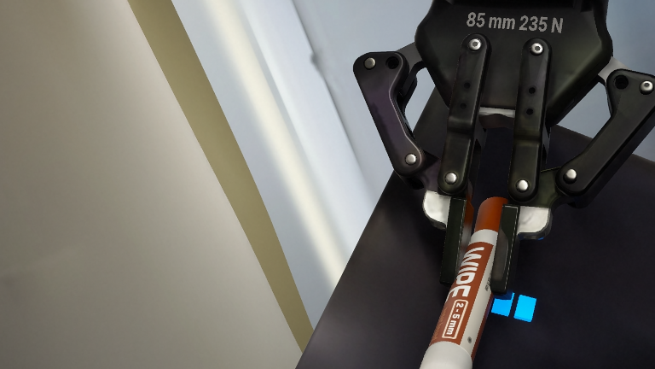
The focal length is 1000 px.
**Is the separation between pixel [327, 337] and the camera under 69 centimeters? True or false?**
True.

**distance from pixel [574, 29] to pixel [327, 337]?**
~16.3 centimeters.

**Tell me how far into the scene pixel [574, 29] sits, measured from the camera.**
~41.6 centimeters.

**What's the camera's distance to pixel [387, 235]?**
~44.4 centimeters.

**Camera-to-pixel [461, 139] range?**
~41.6 centimeters.

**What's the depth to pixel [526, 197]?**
~40.3 centimeters.

